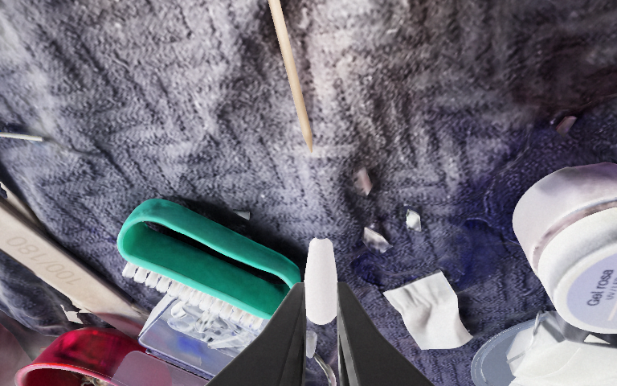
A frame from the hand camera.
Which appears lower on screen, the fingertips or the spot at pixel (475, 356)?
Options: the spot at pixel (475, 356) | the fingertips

the spot at pixel (475, 356)

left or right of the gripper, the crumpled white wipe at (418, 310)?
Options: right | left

right

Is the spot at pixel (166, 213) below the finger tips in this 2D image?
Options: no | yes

no

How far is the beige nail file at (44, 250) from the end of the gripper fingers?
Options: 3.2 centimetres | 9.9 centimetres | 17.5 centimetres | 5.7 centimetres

17.5 centimetres

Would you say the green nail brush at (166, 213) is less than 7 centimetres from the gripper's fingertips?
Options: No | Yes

No

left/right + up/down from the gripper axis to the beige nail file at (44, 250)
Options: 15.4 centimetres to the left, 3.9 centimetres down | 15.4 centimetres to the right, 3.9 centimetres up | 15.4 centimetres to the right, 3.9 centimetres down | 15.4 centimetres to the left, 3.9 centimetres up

15.4 centimetres to the left, 3.9 centimetres down

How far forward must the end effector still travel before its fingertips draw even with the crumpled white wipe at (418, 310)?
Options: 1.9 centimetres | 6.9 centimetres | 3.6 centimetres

6.9 centimetres

